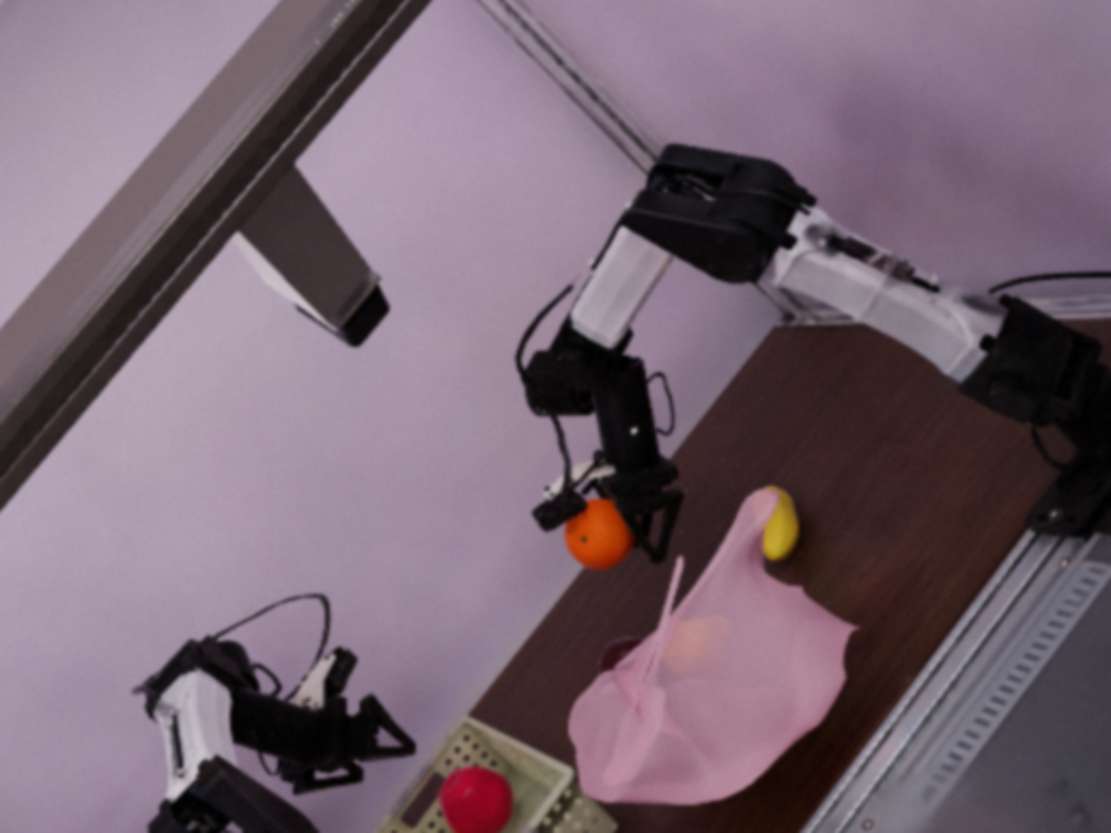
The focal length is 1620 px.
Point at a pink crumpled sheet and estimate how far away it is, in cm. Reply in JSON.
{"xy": [782, 676], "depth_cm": 140.1}
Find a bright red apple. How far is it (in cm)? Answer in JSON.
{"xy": [470, 799], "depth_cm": 173.8}
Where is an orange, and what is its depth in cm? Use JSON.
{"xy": [608, 547], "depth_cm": 164.9}
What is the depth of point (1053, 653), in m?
1.279
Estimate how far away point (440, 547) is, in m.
2.043
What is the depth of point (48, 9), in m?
1.845
